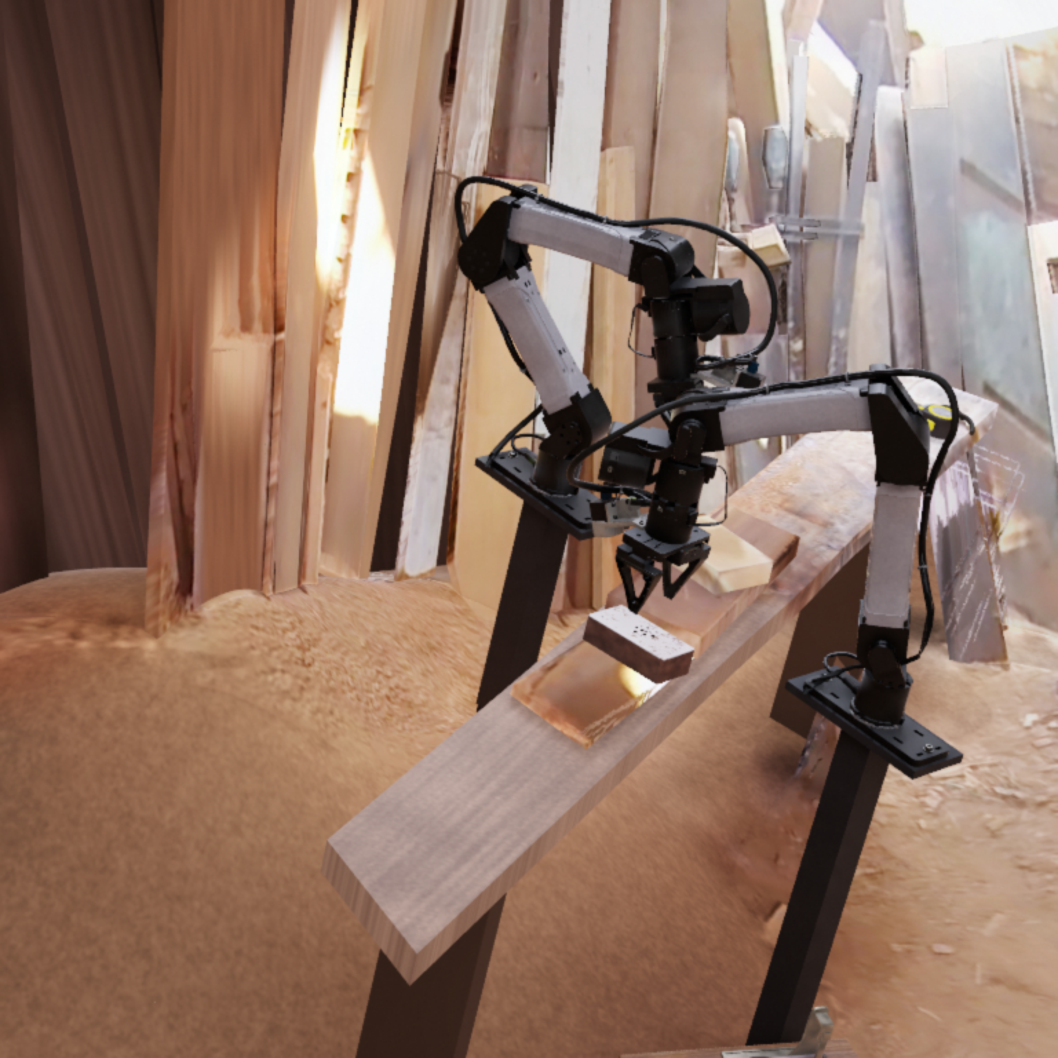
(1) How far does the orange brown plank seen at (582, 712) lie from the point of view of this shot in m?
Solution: The orange brown plank seen at (582, 712) sits about 3.55 metres away.
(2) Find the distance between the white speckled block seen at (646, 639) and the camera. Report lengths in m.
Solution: I'd say 3.66 metres.
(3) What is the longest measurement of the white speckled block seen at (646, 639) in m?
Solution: Maybe 0.14 metres.
